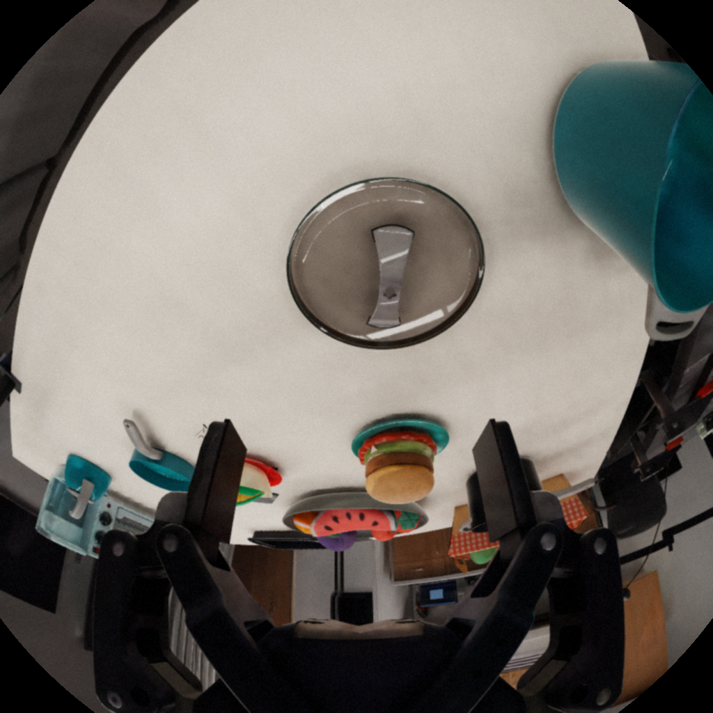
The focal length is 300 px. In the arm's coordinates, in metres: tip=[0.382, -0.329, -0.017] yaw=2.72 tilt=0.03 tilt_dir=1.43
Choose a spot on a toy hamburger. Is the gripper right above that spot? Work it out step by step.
Toy hamburger: at (409, 466)
Spot straight below the gripper: (357, 289)
Gap right in the image ≈ 0.046 m
Gap up in the image ≈ -0.156 m
Image right, in the arm's axes = (cos(yaw), sin(yaw)) = (cos(2.72), sin(2.72)) = (-0.912, 0.409)
Image up, in the arm's axes = (-sin(yaw), cos(yaw)) = (-0.409, -0.912)
Move = gap right × image right + gap up × image up = 0.046 × (-0.912, 0.409) + (-0.156) × (-0.409, -0.912) = (0.022, 0.161) m
Target = tip + move = (0.382, -0.329) + (0.022, 0.161) = (0.404, -0.168) m
Length of the move = √(0.022² + 0.161²) = 0.162 m
Lined up (within 0.02 m)? 0.162 ≥ 0.02, so no
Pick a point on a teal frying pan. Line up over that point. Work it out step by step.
Teal frying pan: at (177, 475)
Spot straight below the gripper: (357, 289)
Gap right in the image ≈ -0.286 m
Gap up in the image ≈ -0.333 m
Image right, in the arm's axes = (cos(yaw), sin(yaw)) = (cos(2.72), sin(2.72)) = (-0.912, 0.409)
Image up, in the arm's axes = (-sin(yaw), cos(yaw)) = (-0.409, -0.912)
Move = gap right × image right + gap up × image up = -0.286 × (-0.912, 0.409) + (-0.333) × (-0.409, -0.912) = (0.397, 0.187) m
Target = tip + move = (0.382, -0.329) + (0.397, 0.187) = (0.779, -0.142) m
Length of the move = √(0.397² + 0.187²) = 0.439 m
Lined up already (within 0.02 m)? 0.439 ≥ 0.02, so no
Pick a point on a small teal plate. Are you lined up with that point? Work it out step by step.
Small teal plate: at (436, 429)
Spot straight below the gripper: (357, 289)
Gap right in the image ≈ 0.077 m
Gap up in the image ≈ -0.159 m
Image right, in the arm's axes = (cos(yaw), sin(yaw)) = (cos(2.72), sin(2.72)) = (-0.912, 0.409)
Image up, in the arm's axes = (-sin(yaw), cos(yaw)) = (-0.409, -0.912)
Move = gap right × image right + gap up × image up = 0.077 × (-0.912, 0.409) + (-0.159) × (-0.409, -0.912) = (-0.005, 0.177) m
Target = tip + move = (0.382, -0.329) + (-0.005, 0.177) = (0.377, -0.152) m
Length of the move = √((-0.005)² + 0.177²) = 0.177 m
Lined up (within 0.02 m)? 0.177 ≥ 0.02, so no
